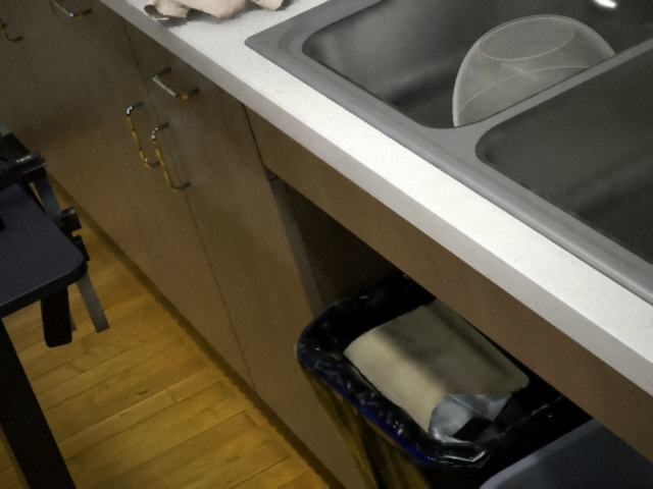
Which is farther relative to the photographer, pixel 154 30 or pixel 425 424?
pixel 154 30

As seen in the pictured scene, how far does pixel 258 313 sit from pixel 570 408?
28.75 inches

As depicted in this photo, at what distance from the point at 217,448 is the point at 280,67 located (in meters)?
1.08

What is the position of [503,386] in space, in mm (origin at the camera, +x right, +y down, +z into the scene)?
(205, 165, 1907)

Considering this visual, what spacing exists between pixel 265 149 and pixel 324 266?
0.21m

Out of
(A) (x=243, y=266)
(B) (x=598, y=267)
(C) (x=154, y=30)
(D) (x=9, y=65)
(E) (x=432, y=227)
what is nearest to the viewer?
(B) (x=598, y=267)

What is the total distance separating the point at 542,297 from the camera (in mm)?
1306

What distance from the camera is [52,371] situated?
10.106ft

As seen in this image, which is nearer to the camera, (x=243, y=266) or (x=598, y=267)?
(x=598, y=267)

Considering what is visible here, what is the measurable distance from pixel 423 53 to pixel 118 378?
1266 mm

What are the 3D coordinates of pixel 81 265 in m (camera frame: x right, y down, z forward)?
(-0.242, 0.021, 1.622)

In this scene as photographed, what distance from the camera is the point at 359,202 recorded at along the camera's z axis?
172.9cm

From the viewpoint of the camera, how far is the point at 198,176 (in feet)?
7.67

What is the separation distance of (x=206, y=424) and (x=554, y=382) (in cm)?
140.9

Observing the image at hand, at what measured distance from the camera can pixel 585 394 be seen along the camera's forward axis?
1.41 m

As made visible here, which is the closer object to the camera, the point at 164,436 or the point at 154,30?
the point at 154,30

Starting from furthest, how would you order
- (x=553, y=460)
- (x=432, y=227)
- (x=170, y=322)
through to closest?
(x=170, y=322) → (x=553, y=460) → (x=432, y=227)

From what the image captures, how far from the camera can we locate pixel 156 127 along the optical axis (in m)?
2.35

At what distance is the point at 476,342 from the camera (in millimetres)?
1984

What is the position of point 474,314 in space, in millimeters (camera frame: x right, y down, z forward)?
(141, 66, 1567)

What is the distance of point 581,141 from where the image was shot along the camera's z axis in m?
1.59

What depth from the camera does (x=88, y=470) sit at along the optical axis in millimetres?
2778
